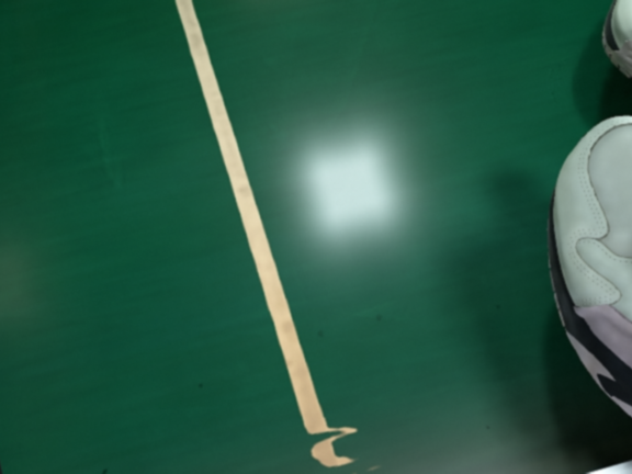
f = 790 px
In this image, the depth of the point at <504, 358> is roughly 0.43 metres.
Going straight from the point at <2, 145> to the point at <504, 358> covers 0.34 metres.
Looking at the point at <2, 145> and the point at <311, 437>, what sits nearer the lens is the point at <311, 437>.
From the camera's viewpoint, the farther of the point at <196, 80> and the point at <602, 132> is the point at <196, 80>.
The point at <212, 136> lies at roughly 0.51 metres from the camera.
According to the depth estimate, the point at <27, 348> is 0.45 metres from the camera.
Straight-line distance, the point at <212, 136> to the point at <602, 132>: 0.24 metres.
